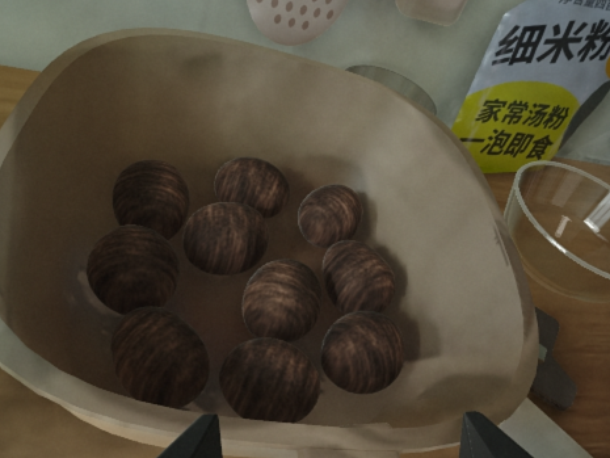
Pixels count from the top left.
- camera-to-dark brown ball at column 286, row 294 distance: 28 centimeters.
- direct distance the clear bowl at column 594, row 247–point column 293, row 438: 36 centimeters.
- the clear bowl at column 594, row 247 depth from viewpoint: 43 centimeters.
